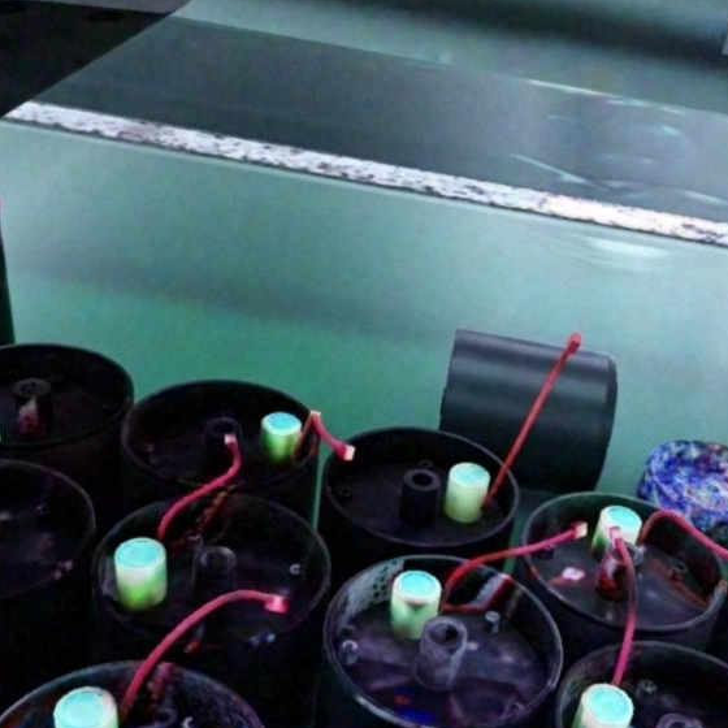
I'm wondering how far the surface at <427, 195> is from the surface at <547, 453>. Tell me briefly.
Best guess: 441 millimeters.
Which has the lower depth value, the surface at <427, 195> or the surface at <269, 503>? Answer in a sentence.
It looks like the surface at <269, 503> is nearer.
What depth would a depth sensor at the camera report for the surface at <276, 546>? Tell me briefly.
Around 348 millimeters.
